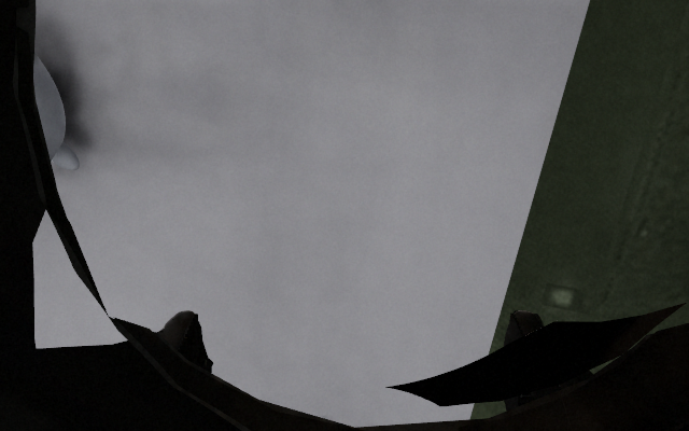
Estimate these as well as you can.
Operator: fingertips to the point at column 445, row 333 under 6 inches?
Robot: nope
Operator: By how much, and which way, is the point at column 426, row 304 off to the side of the gripper?
Robot: 2.2 inches right
Operator: Is the point at column 401, row 106 located at the right of the gripper, in this picture?
Robot: yep
